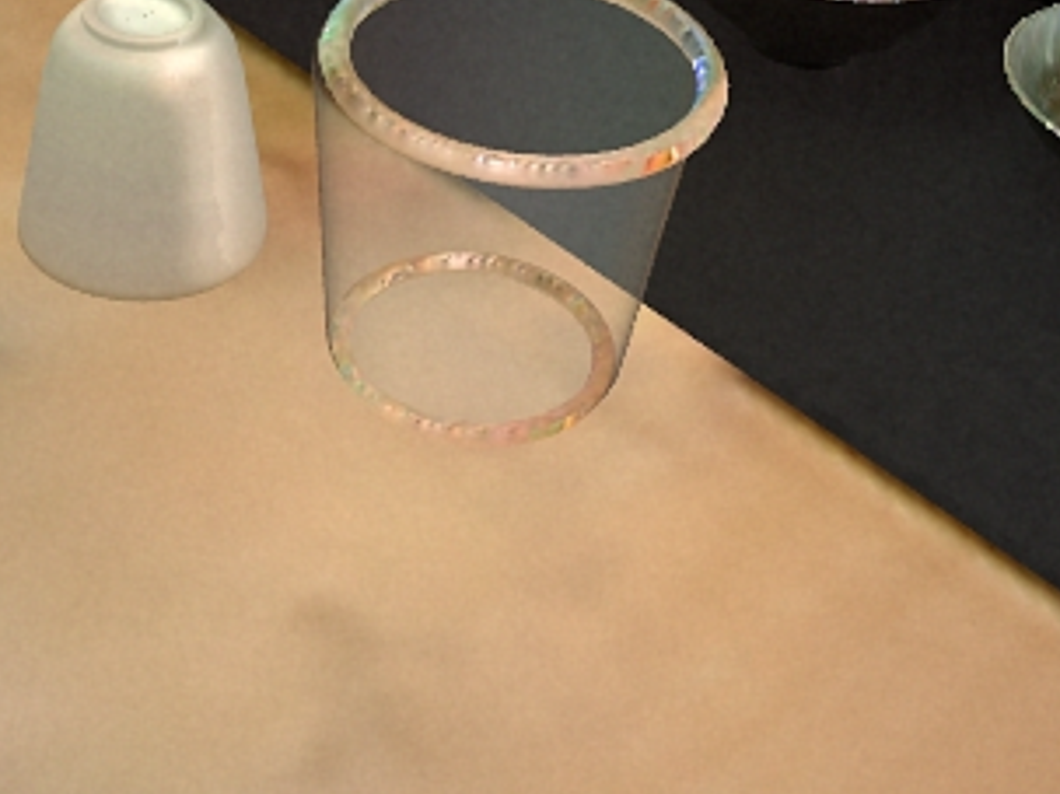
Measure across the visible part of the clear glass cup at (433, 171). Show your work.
Real size ~ 6.7 cm
Edges: (315, 124), (653, 260)
Size in the image = sqrt((653 - 315)**2 + (260 - 124)**2) = 364 px
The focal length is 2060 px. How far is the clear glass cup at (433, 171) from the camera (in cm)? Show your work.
Depth = focal length * real size / size in the image = 2060 * 6.7 / 364 = 37.9 cm
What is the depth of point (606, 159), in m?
0.348
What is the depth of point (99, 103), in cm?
40.3
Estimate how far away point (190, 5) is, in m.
0.416
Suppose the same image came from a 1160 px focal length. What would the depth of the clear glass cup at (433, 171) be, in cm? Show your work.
Depth = focal length * real size / size in the image = 1160 * 6.7 / 364 = 21.4 cm
